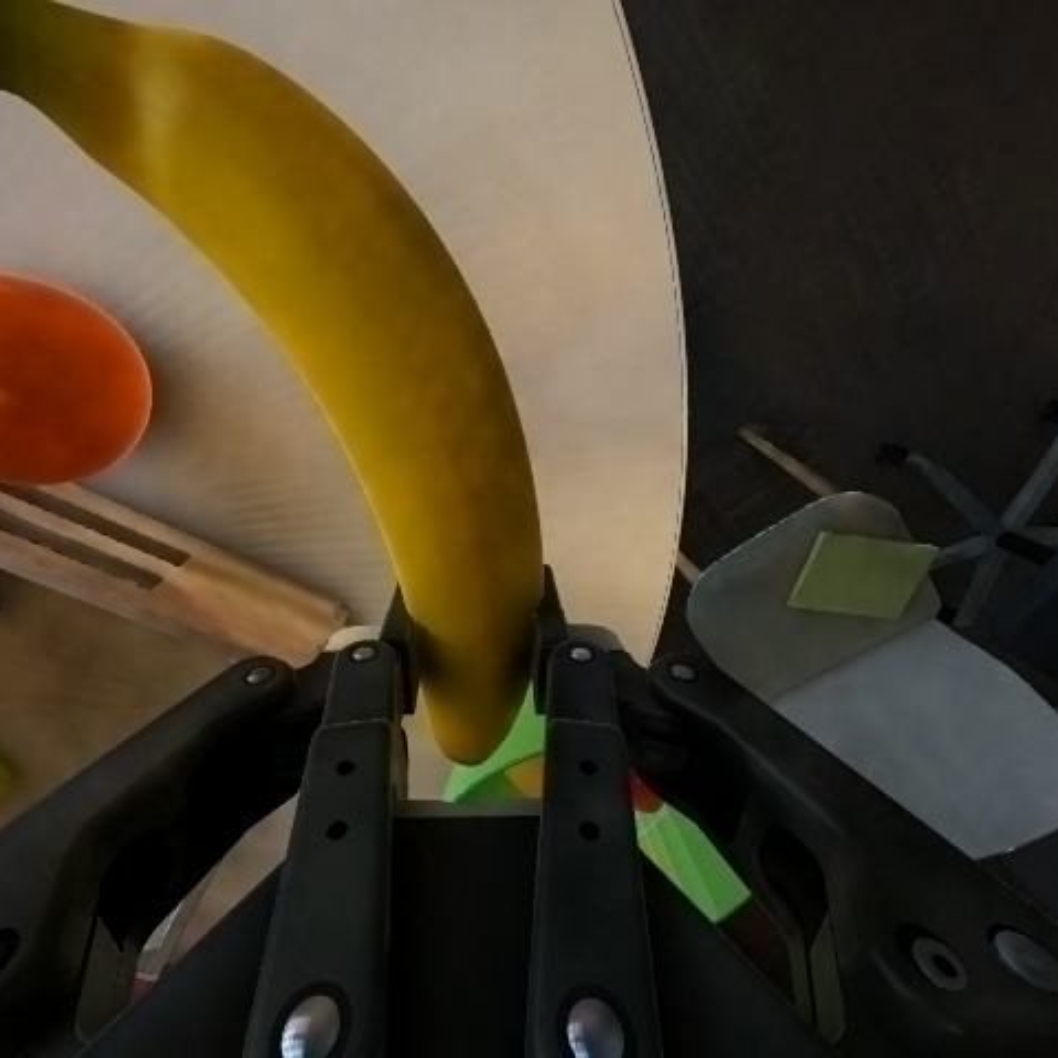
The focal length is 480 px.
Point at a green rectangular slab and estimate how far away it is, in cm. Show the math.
Pixel: (845, 565)
Endpoints: (803, 568), (919, 583)
Span in pixels = √((919 - 803)² + (583 - 568)²) = 117 px
True span ≈ 24.7 cm
Distance from the camera = focal length × true span / span in pixels = 480 × 24.7 / 117 = 101.3 cm
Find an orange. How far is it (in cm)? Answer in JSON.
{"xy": [40, 400], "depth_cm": 14.5}
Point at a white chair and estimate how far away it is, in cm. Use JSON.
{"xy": [973, 730], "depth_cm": 87.5}
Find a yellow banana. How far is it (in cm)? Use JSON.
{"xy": [276, 217], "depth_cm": 7.5}
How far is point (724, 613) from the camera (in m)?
1.019
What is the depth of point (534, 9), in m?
0.157
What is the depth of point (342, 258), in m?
0.077
